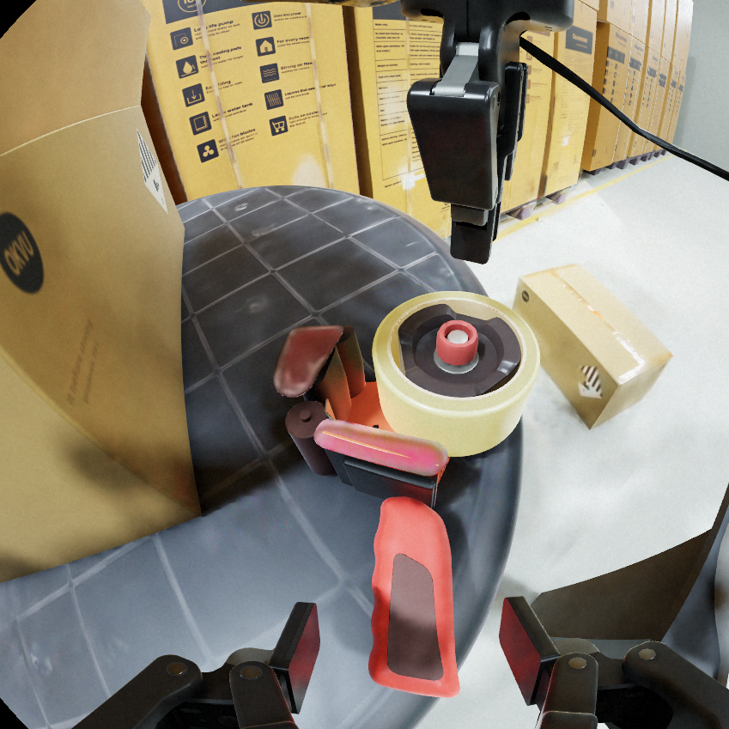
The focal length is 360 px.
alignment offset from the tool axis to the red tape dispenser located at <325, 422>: Left: 0.040m and up: 0.069m
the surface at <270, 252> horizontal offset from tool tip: Left: 0.157m
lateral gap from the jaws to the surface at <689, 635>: Right: 0.164m
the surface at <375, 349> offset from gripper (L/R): Left: 0.017m
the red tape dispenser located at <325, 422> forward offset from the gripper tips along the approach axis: 0.058m
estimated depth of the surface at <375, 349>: 0.201m
